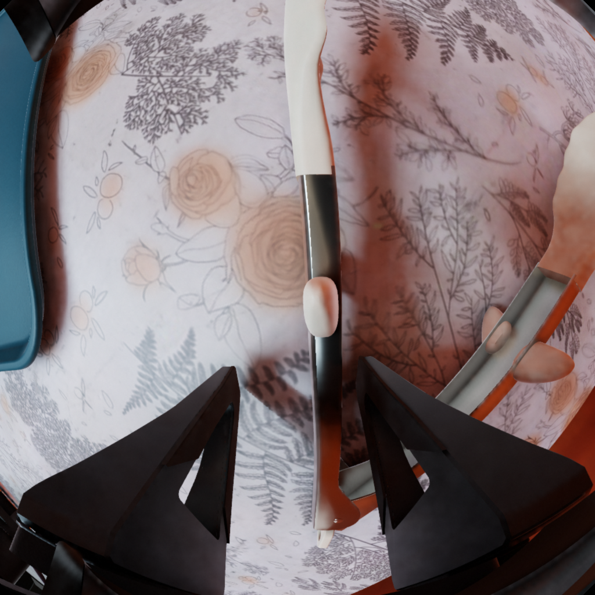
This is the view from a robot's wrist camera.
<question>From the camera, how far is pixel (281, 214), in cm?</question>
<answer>9.7</answer>
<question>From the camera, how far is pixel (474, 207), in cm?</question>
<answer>9.5</answer>
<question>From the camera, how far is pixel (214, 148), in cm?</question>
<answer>9.4</answer>
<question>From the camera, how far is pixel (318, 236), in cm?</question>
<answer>6.1</answer>
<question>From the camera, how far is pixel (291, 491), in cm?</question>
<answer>11.5</answer>
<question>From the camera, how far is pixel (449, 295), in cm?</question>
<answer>10.0</answer>
